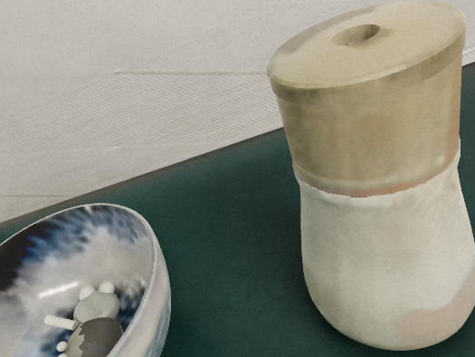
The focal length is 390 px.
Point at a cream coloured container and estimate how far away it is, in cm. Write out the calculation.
Pixel: (381, 238)
Opposite edges: (364, 8), (382, 349)
Apparent size = √((382 - 364)² + (349 - 8)²) = 341 px
Actual size ≈ 11.2 cm
Depth = focal length · actual size / apparent size = 390 · 11.2 / 341 = 12.8 cm
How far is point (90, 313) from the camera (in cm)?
19.6
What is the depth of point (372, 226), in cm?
11.6
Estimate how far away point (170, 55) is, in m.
0.298
